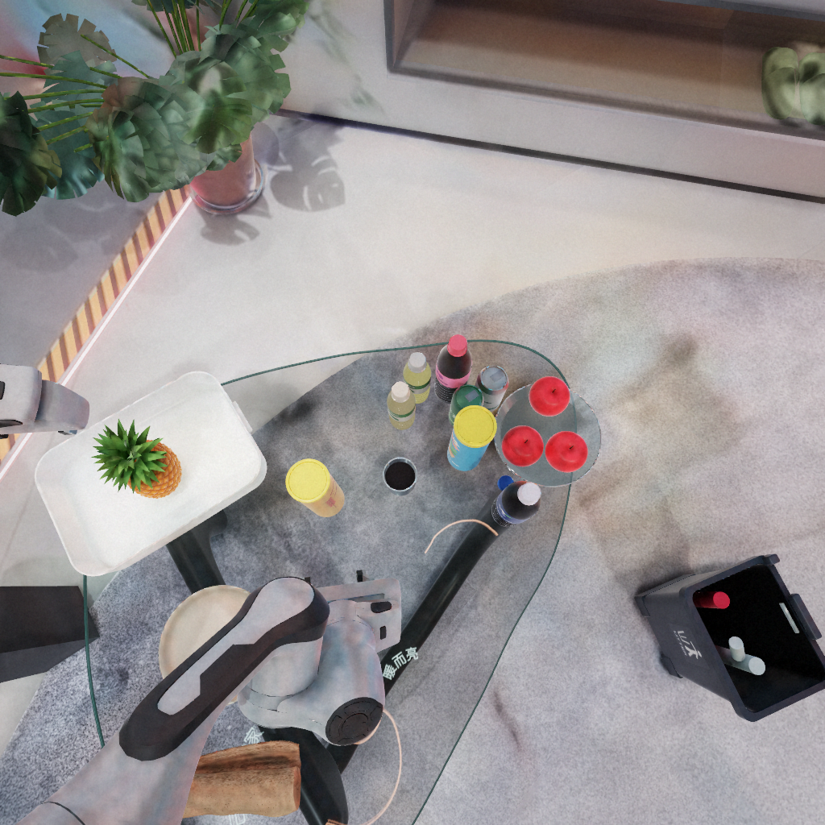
How far should the jaws open to grab the red apple at (557,391)? (Unit: metres) A rough figure will do. Number only. Answer: 0.08
Estimate how far from the lens the pineapple is. (Unit: metres) A rough figure will do. Number only. Answer: 0.86
How much distance lies between the pineapple at (122,456) and the potted plant at (209,125), point to point? (Unit: metres) A rough figure will do. Number only. Answer: 0.66
how far away is the red apple at (557,391) from the brown half-cylinder at (273,770)
(Unit: metres) A rough figure will do. Number only. Answer: 0.79
